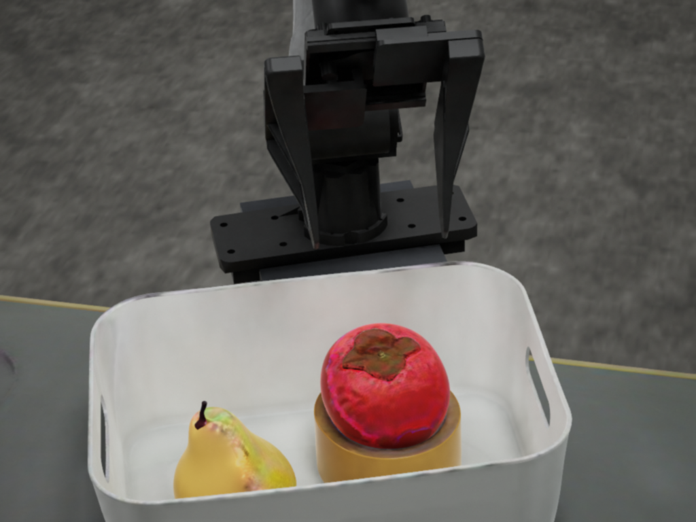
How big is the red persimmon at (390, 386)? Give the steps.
Physical size ~ 8.0 cm
Endpoints: (320, 386), (449, 386)
Size in pixels = 449 - 320 = 129 px
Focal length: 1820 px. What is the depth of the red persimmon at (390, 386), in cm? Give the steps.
Depth = focal length * physical size / size in pixels = 1820 * 8.0 / 129 = 112.9 cm
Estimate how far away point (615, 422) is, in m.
1.200
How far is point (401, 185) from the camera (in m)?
1.475
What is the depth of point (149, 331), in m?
1.184
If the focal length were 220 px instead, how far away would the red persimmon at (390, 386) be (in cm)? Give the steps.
Depth = focal length * physical size / size in pixels = 220 * 8.0 / 129 = 13.6 cm
